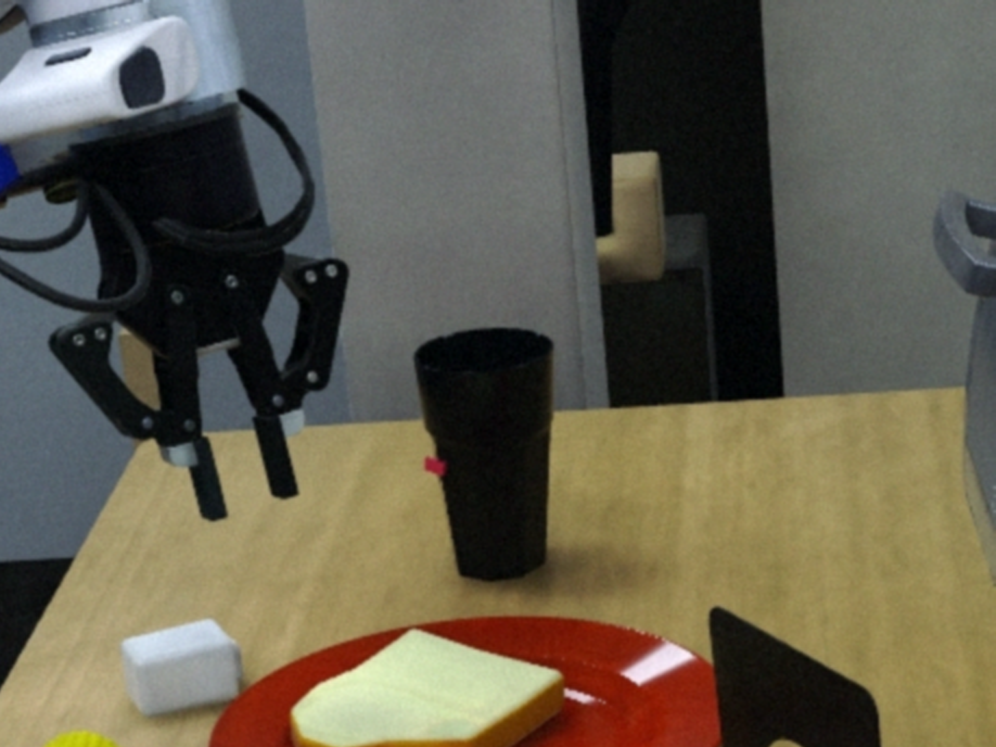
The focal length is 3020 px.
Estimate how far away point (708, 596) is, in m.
1.64
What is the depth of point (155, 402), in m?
2.79
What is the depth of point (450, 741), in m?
1.45
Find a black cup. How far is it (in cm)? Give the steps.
Pixel: (465, 391)
Edges: (483, 328), (483, 581)
Apparent size = 581 − 328 = 253 px
Actual size ≈ 14.3 cm
Distance = focal length × actual size / apparent size = 3020 × 14.3 / 253 = 170.7 cm
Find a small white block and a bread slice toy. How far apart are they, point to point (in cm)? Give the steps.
Small white block: at (209, 674), depth ≈ 157.0 cm
Bread slice toy: at (443, 695), depth ≈ 148.2 cm
Difference in the image plane ≈ 11.8 cm
Depth difference = 157.0 − 148.2 = 8.8 cm
Straight-line distance = √(difference in the image plane² + depth difference²) = √(11.8² + 8.8²) = 14.7 cm
